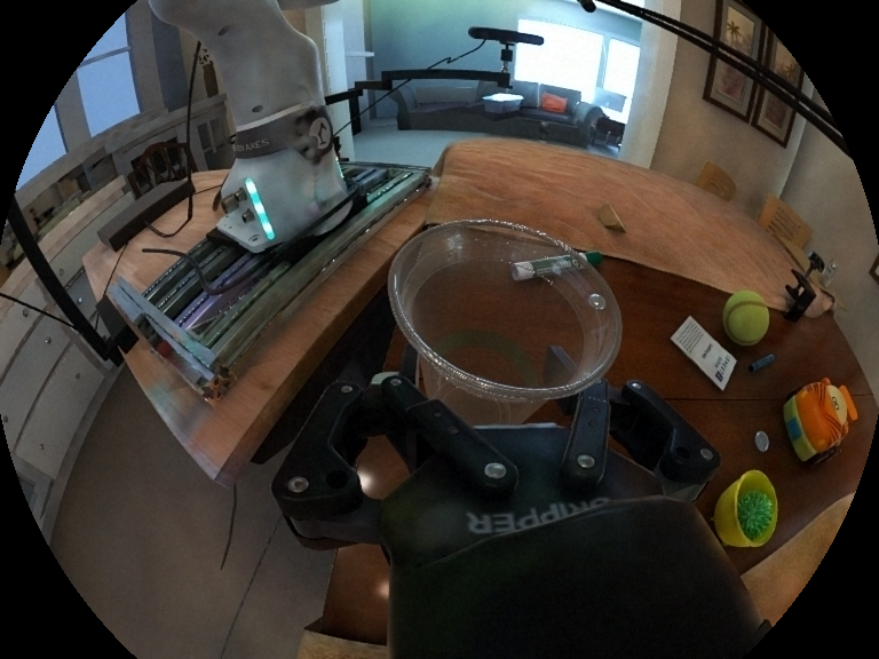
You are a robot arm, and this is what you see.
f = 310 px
the white paper packet at 713,367 lateral side relative to the gripper	Right
Hand cam up/down from the gripper axis for the clear cup at 490,290	Up
the tennis ball at 750,314 alignment move from the tool axis	Right: 31.0cm, up: 1.5cm
closer_to_gripper the point at 349,198 or the point at 623,304	The point at 623,304
the clear cup at 490,290 sideways correction	Right: 0.4cm
depth reading for the clear cup at 490,290	16.7cm
sideways offset of the point at 302,249 from fingertips	Left: 17.6cm
gripper line to the white paper packet at 713,367, vertical (wrist cam)	Down: 4.0cm
